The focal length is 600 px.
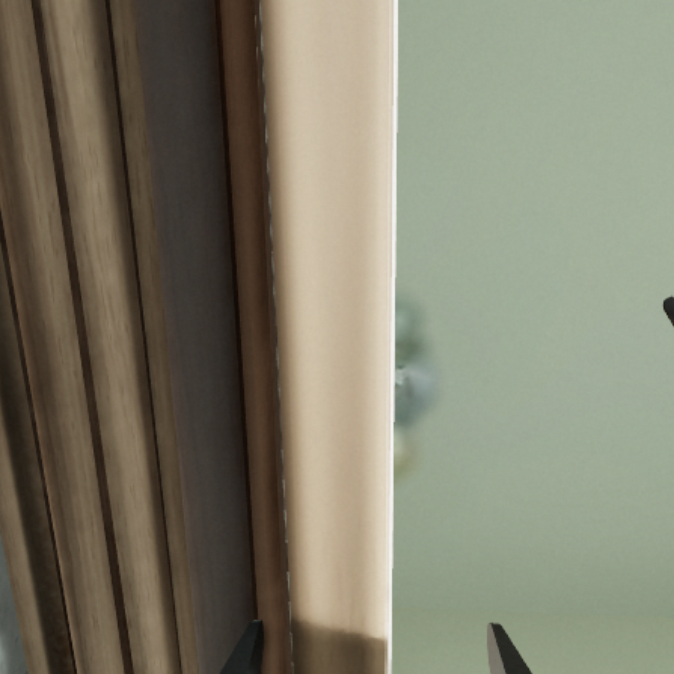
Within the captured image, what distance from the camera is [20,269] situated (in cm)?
14.1

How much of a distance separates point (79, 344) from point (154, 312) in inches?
0.80

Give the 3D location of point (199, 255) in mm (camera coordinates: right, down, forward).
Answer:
(-25, -15, 112)

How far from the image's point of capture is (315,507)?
0.083 meters

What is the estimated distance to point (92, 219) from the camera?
137mm

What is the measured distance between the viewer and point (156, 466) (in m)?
0.159

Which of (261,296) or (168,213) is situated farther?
(261,296)

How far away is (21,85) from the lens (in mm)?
126

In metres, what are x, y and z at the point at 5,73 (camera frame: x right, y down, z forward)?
(-0.069, -0.055, 0.126)

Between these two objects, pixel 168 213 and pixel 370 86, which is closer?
pixel 370 86

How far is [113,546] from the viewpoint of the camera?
6.66 inches

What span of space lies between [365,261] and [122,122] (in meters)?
0.085

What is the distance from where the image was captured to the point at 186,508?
5.18 inches

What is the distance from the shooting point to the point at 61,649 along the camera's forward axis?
0.180m

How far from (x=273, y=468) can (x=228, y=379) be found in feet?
0.141

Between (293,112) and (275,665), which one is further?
(275,665)

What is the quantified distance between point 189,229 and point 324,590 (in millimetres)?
64
